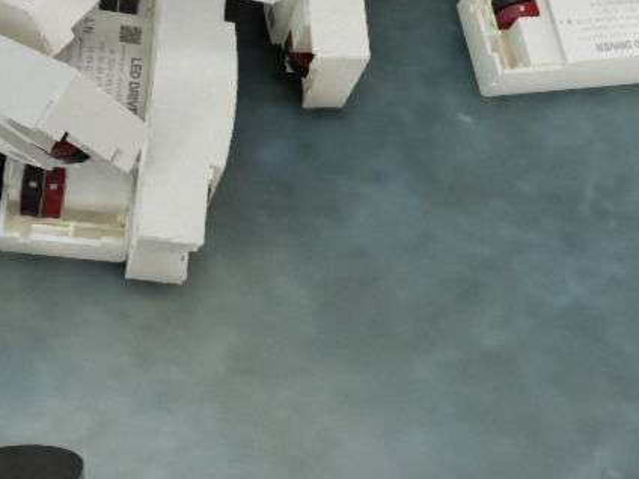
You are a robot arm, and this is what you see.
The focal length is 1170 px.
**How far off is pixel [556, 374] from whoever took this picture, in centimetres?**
36.5 cm

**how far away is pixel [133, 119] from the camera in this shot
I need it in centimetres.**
29.6 cm

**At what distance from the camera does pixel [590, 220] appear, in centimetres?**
38.6 cm

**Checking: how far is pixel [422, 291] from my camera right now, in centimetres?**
36.4 cm

